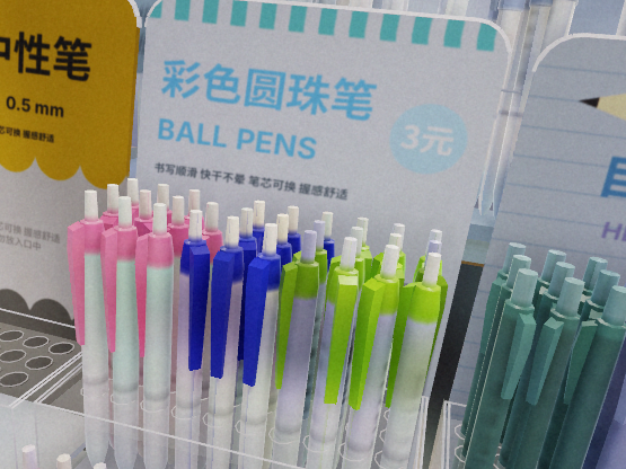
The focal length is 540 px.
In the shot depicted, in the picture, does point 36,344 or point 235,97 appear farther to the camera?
point 36,344

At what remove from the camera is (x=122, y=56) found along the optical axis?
27.1 cm

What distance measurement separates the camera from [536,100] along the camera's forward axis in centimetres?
23.8

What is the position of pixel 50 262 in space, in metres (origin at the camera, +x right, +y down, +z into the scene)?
(-0.145, 0.015, 0.300)

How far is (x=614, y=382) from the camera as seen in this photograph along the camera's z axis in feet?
0.695

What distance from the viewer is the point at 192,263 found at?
0.217 metres

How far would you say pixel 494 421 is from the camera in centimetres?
20.8

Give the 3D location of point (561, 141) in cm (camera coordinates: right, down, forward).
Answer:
(10.8, -4.0, 23.9)

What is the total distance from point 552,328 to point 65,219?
0.799 feet

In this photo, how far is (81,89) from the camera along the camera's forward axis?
0.280 m

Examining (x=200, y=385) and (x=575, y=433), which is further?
(x=200, y=385)

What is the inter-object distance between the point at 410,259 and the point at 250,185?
0.085 meters

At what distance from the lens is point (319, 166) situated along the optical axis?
10.25 inches

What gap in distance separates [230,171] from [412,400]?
13.7 centimetres

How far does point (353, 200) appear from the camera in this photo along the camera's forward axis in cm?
25.9

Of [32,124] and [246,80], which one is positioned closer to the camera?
[246,80]

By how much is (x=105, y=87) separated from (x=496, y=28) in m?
0.187
